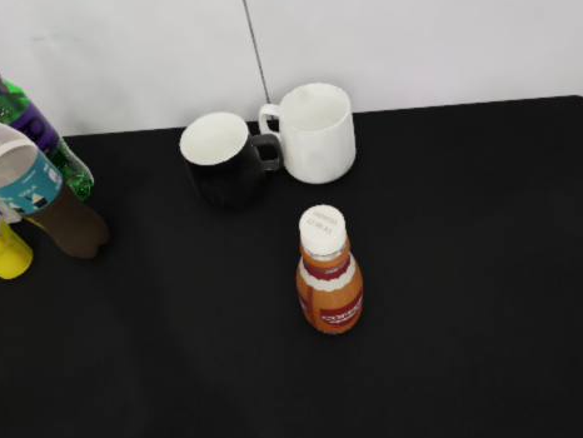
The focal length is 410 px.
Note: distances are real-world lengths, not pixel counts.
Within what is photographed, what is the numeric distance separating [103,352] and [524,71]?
0.594 metres

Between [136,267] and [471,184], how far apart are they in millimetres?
409

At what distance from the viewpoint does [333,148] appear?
0.477 metres

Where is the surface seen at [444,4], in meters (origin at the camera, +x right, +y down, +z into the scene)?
(0.163, -0.231, 0.454)

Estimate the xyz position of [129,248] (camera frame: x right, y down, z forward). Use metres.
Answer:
(-0.206, 0.037, 0.509)

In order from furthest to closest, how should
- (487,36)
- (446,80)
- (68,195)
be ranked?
1. (446,80)
2. (487,36)
3. (68,195)

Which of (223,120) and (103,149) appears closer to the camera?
(223,120)

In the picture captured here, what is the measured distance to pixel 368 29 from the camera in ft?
1.572

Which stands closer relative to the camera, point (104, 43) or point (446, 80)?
point (104, 43)

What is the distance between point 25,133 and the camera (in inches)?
17.50

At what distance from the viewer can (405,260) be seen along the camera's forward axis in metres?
0.458

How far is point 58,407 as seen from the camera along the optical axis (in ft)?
1.359

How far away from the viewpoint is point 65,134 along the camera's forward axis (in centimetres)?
64.4

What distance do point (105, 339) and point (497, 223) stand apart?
1.470 feet

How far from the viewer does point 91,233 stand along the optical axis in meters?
0.479

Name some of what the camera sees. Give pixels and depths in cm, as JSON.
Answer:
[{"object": "orange brown coffee bottle", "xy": [328, 255], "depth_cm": 30.5}, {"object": "white cup", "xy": [329, 152], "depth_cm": 47.9}, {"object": "yellow cup", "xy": [3, 243], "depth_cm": 46.2}, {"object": "cola", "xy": [84, 230], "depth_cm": 46.9}]

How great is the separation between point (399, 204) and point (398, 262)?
2.95 inches

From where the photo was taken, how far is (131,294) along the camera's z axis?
47.4 centimetres
